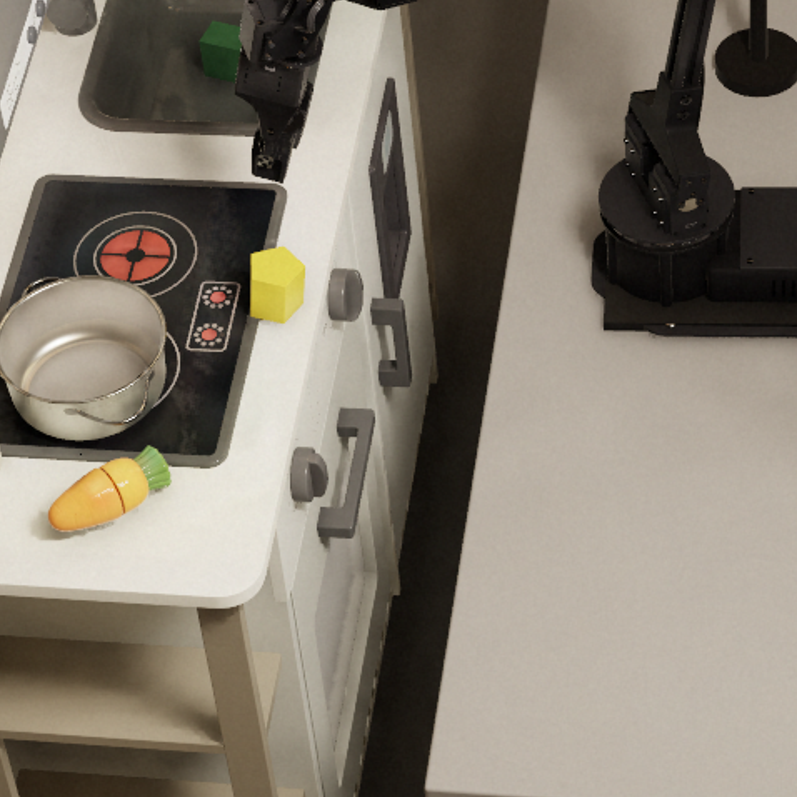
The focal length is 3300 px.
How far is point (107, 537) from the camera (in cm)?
223.0
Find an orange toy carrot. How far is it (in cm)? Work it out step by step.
Pixel: (112, 491)
Endpoints: (50, 521), (166, 463)
Size in pixels = √((166 − 50)² + (521 − 463)²) = 130 px
Real size ≈ 8.8 cm
Distance = focal length × real size ÷ size in pixels = 3300 × 8.8 ÷ 130 = 223.4 cm
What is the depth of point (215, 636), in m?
2.239
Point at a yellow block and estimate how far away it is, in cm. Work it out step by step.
Pixel: (272, 265)
Endpoints: (277, 246), (277, 323)
Size in pixels = 323 − 246 = 77 px
Real size ≈ 5.4 cm
Distance = focal length × real size ÷ size in pixels = 3300 × 5.4 ÷ 77 = 231.4 cm
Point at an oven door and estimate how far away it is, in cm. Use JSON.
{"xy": [327, 594], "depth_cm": 256.3}
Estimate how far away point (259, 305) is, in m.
2.342
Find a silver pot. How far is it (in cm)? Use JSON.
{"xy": [104, 345], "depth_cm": 234.7}
